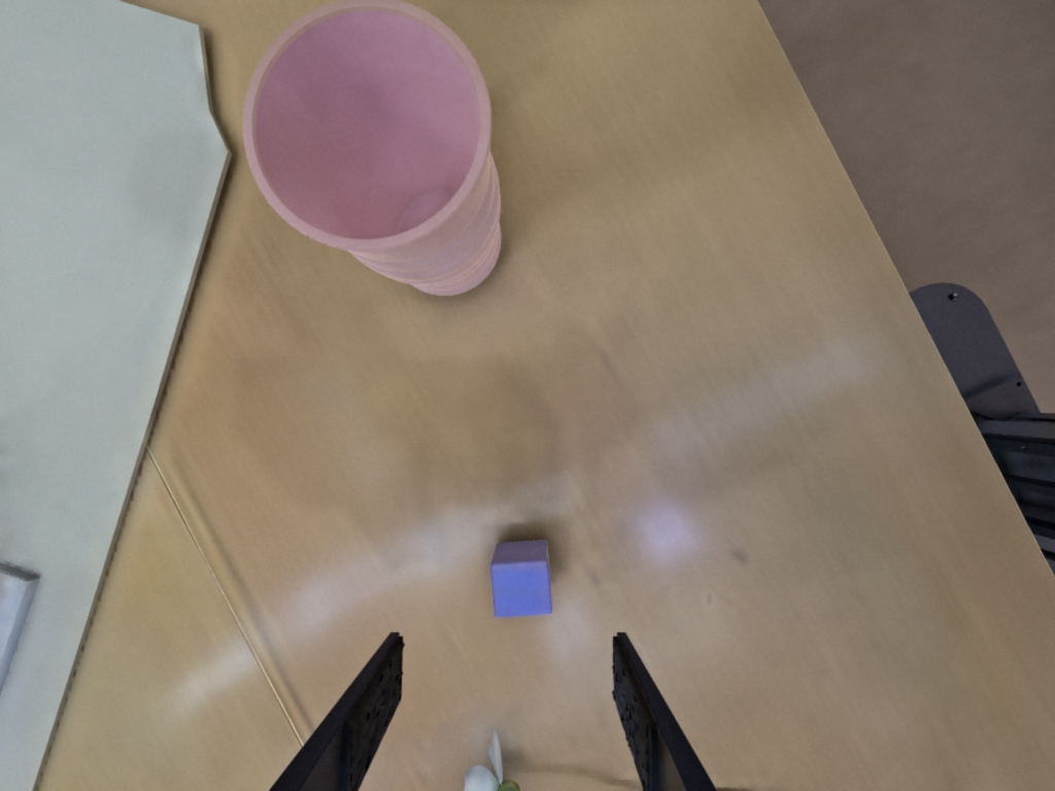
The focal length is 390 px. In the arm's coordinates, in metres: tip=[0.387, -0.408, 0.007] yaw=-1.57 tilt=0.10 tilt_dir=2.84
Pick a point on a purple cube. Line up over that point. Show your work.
Purple cube: pixel (523, 586)
Going straight down, the gripper lands at: (516, 590)
Offset right in the image ≈ 0.006 m
Offset up in the image ≈ 0.016 m
Image right, in the arm's axes = (cos(yaw), sin(yaw)) = (cos(-1.57), sin(-1.57)) = (0.001, -1.000)
Image up, in the arm's axes = (-sin(yaw), cos(yaw)) = (1.000, 0.001)
Move = offset right · image right + offset up · image up = 0.006 · (0.001, -1.000) + 0.016 · (1.000, 0.001) = (0.016, -0.006) m
Goal = tip + move = (0.387, -0.408) + (0.016, -0.006) = (0.403, -0.414) m
Length of the move = √(0.016² + (-0.006)²) = 0.017 m
Lined up to begin with (within 0.02 m)? 0.017 < 0.02, so yes
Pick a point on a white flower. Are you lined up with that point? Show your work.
White flower: pixel (481, 775)
Going straight down, the gripper lands at: (516, 590)
Offset right in the image ≈ -0.017 m
Offset up in the image ≈ -0.093 m
Image right, in the arm's axes = (cos(yaw), sin(yaw)) = (cos(-1.57), sin(-1.57)) = (0.001, -1.000)
Image up, in the arm's axes = (-sin(yaw), cos(yaw)) = (1.000, 0.001)
Move = offset right · image right + offset up · image up = -0.017 · (0.001, -1.000) + (-0.093) · (1.000, 0.001) = (-0.093, 0.017) m
Goal = tip + move = (0.387, -0.408) + (-0.093, 0.017) = (0.294, -0.391) m
Length of the move = √((-0.093)² + 0.017²) = 0.095 m
Lined up (within 0.02 m)? 0.095 ≥ 0.02, so no
